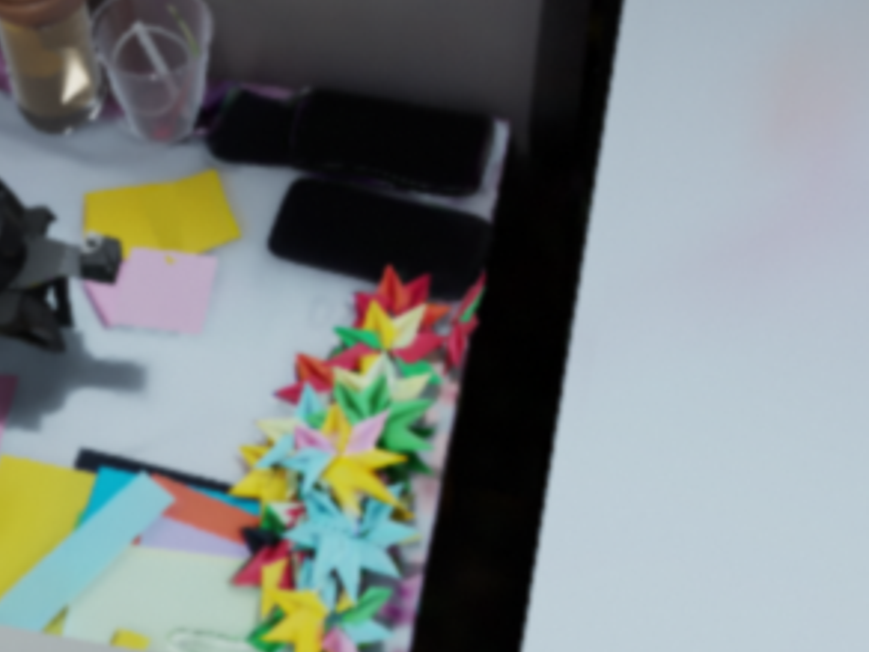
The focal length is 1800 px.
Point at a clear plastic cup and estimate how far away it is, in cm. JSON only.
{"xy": [174, 102], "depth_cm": 147.0}
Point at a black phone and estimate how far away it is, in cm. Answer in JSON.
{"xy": [373, 242], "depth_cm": 146.1}
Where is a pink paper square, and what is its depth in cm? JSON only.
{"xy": [186, 290], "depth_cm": 145.0}
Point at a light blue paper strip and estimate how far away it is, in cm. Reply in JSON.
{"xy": [58, 582], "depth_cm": 130.8}
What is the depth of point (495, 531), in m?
2.128
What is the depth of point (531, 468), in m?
2.083
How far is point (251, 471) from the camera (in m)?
1.350
